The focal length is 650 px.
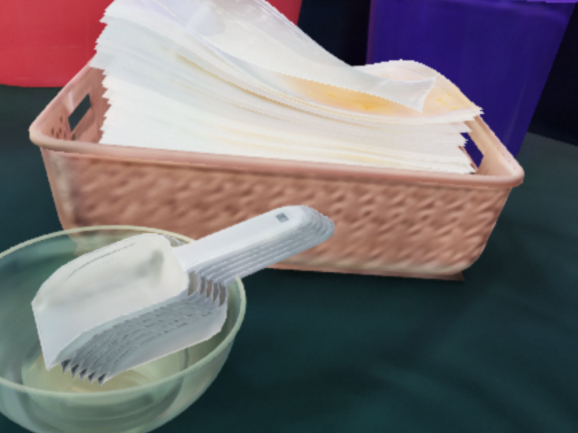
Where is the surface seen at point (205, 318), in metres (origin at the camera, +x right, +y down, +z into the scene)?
(-0.037, 0.046, 0.299)

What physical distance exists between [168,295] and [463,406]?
16.7 centimetres

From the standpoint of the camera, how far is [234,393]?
34.4 centimetres

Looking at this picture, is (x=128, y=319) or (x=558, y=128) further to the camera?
(x=558, y=128)

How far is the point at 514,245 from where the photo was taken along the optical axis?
51.1 centimetres

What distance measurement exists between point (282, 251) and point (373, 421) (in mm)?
99

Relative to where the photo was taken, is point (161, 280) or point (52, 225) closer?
point (161, 280)

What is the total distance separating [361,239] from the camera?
16.73 inches

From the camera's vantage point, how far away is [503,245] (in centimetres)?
51.0

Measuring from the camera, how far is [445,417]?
344 mm

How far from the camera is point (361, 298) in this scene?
429 mm

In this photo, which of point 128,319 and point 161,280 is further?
point 161,280

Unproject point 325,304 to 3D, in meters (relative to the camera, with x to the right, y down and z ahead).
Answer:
(0.023, 0.056, 0.419)

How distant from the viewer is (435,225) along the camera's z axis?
1.376ft

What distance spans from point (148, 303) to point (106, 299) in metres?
0.021

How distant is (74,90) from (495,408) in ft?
1.126

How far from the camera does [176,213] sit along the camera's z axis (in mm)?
411
